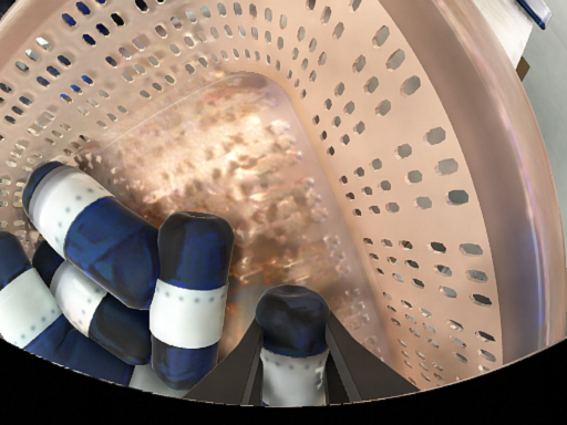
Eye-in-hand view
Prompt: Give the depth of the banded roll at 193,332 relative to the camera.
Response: 0.116 m

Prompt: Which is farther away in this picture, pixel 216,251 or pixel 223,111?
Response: Pixel 223,111

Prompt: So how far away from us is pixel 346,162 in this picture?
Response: 0.120 m

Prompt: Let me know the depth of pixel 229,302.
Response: 0.155 m

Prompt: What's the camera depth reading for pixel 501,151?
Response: 0.045 m

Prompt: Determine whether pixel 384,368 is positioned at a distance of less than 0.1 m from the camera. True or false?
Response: True

